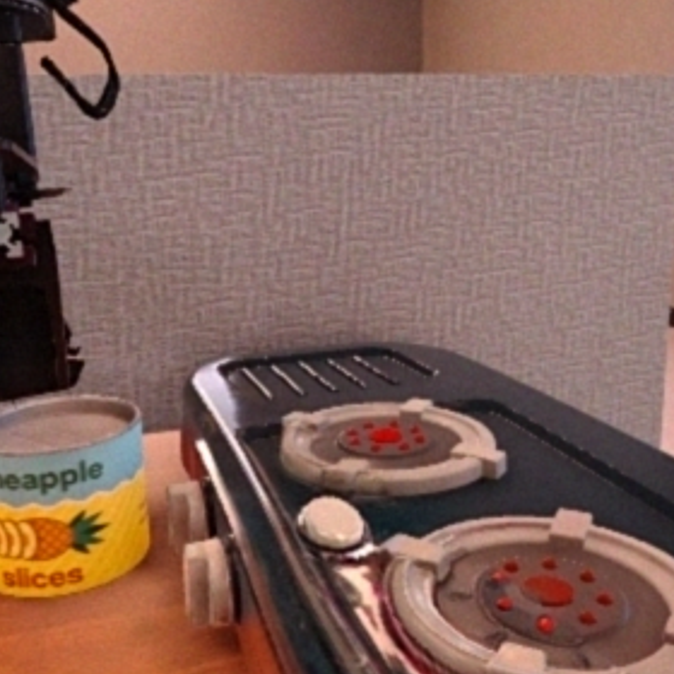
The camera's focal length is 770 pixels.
In this photo, of the surface at 530,506 and the surface at 460,311, the one closer to the camera is the surface at 530,506.
The vector from the surface at 566,347 to the surface at 352,518 has a length of 34.1 cm.
Comparing how far the surface at 566,347 and the surface at 352,518 are from the camera, the farther is the surface at 566,347.
